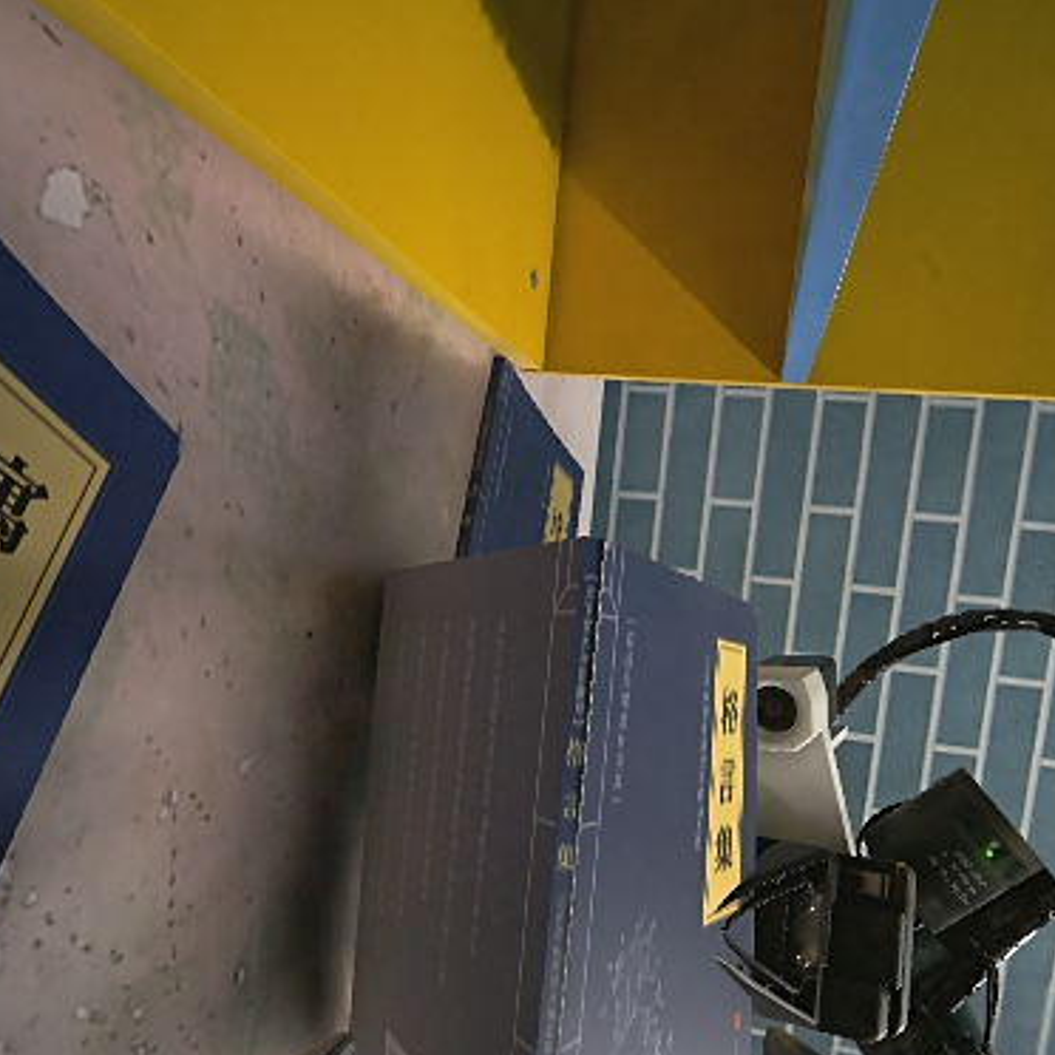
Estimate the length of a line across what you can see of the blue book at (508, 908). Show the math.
Real span ≈ 12.9 cm
Opposite edges: (357, 904), (731, 914)
Span in the image = √((731 - 357)² + (914 - 904)²) = 374 px
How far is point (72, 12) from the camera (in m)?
0.143
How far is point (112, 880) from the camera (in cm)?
18.4
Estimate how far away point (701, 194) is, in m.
0.406
